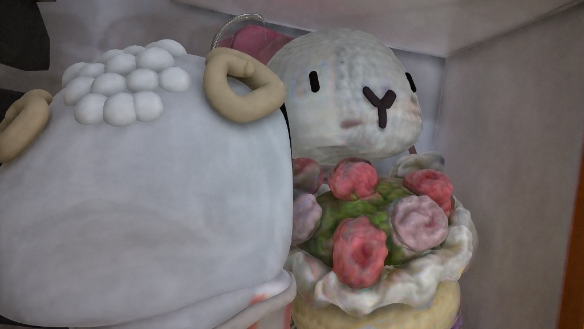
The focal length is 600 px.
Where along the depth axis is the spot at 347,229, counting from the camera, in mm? 168 millimeters.
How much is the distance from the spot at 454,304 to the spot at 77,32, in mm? 177 millimeters.
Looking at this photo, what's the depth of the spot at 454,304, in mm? 189 millimeters.
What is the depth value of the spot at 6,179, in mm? 139 millimeters.
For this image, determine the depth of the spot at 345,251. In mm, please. 165 millimeters.
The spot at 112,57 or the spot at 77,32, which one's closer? The spot at 112,57.
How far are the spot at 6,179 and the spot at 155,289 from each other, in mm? 43 millimeters.
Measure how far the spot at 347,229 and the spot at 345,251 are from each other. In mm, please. 6 millimeters.
